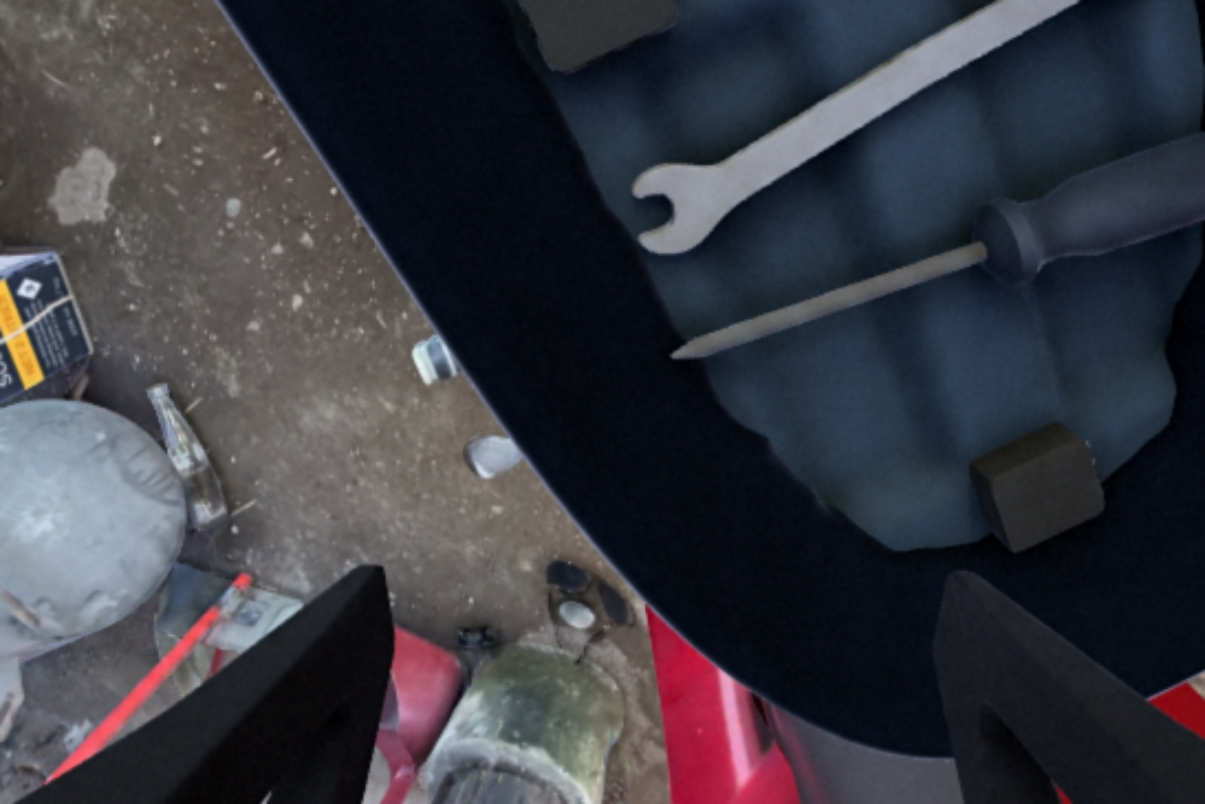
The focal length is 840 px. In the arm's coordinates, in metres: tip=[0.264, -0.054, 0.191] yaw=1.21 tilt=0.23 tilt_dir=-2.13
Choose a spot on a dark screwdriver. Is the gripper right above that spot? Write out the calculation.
Dark screwdriver: pixel (1175, 175)
Going straight down, the gripper lands at: (769, 263)
Error right in the picture: about 0.092 m
Error up in the picture: about 0.028 m
Picture right, in the arm's axes = (cos(yaw), sin(yaw)) = (cos(1.21), sin(1.21)) = (0.353, 0.936)
Picture up, in the arm's axes = (-sin(yaw), cos(yaw)) = (-0.936, 0.353)
Move = error right * picture right + error up * picture up = 0.092 * (0.353, 0.936) + 0.028 * (-0.936, 0.353) = (0.006, 0.096) m
Target = tip + move = (0.264, -0.054) + (0.006, 0.096) = (0.270, 0.042) m
Length of the move = sqrt(0.006^2 + 0.096^2) = 0.096 m
Lined up (within 0.02 m)? 0.096 >= 0.02, so no
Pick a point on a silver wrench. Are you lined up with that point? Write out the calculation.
Silver wrench: pixel (728, 183)
Going straight down, the gripper lands at: (769, 263)
Error right in the picture: about -0.010 m
Error up in the picture: about 0.025 m
Picture right, in the arm's axes = (cos(yaw), sin(yaw)) = (cos(1.21), sin(1.21)) = (0.353, 0.936)
Picture up, in the arm's axes = (-sin(yaw), cos(yaw)) = (-0.936, 0.353)
Move = error right * picture right + error up * picture up = -0.010 * (0.353, 0.936) + 0.025 * (-0.936, 0.353) = (-0.027, -0.001) m
Target = tip + move = (0.264, -0.054) + (-0.027, -0.001) = (0.237, -0.055) m
Length of the move = sqrt((-0.027)^2 + (-0.001)^2) = 0.027 m
Lined up (within 0.02 m)? 0.027 >= 0.02, so no
